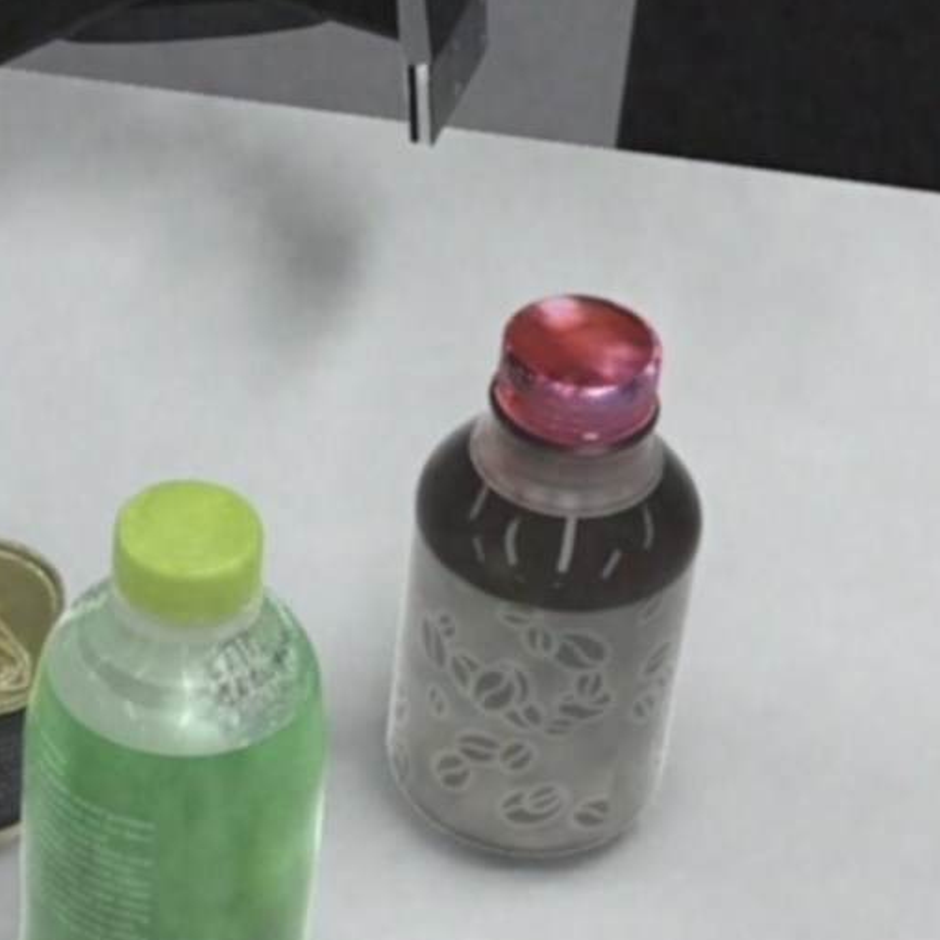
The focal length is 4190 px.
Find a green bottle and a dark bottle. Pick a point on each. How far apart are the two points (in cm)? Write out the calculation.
Green bottle: at (145, 783), depth ≈ 83.7 cm
Dark bottle: at (546, 600), depth ≈ 92.0 cm
Offset across the image ≈ 8.9 cm
Depth offset = 92.0 − 83.7 = 8.3 cm
Total distance = √(offset across the image² + depth offset²) = √(8.9² + 8.3²) = 12.2 cm
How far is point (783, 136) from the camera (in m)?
1.698
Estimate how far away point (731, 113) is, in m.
1.694
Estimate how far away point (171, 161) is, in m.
1.173
